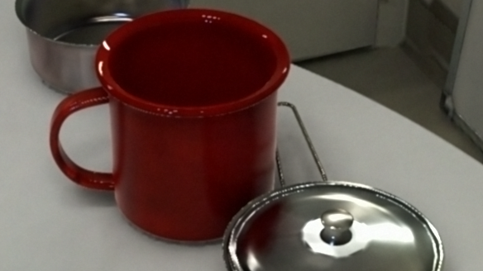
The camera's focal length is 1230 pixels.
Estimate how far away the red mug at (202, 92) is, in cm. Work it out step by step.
True size ≈ 11.2 cm
Edge pixels: (120, 211), (254, 20)
Size in the image = sqrt((254 - 120)^2 + (211 - 20)^2) = 233 px
Distance = focal length * true size / size in the image = 1230 * 11.2 / 233 = 59.1 cm
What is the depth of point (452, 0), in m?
1.934
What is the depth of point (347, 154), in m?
0.645
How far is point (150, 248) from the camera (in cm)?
59.1
